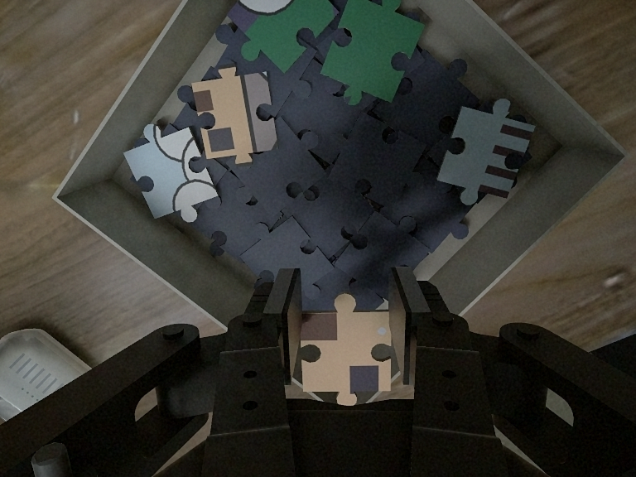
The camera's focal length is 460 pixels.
Pixel (166, 445) appears at a camera distance of 10 centimetres.
The image puts pixel (579, 469) at a depth of 9 centimetres.
The distance from the camera to pixel (67, 263) is 24 centimetres.
